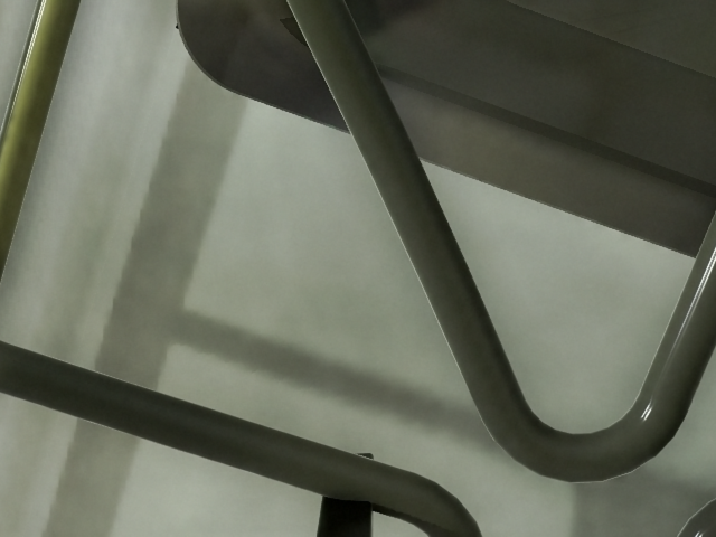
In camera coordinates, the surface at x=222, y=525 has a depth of 193 mm.
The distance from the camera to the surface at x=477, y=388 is 136 mm.
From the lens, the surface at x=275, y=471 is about 139 mm away.
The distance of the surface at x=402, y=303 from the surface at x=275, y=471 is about 54 mm.
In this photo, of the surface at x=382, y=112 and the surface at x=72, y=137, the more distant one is the surface at x=72, y=137.
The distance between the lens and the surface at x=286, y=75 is 172 mm.
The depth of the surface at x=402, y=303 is 183 mm.
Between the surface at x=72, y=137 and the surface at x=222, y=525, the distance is 82 mm.
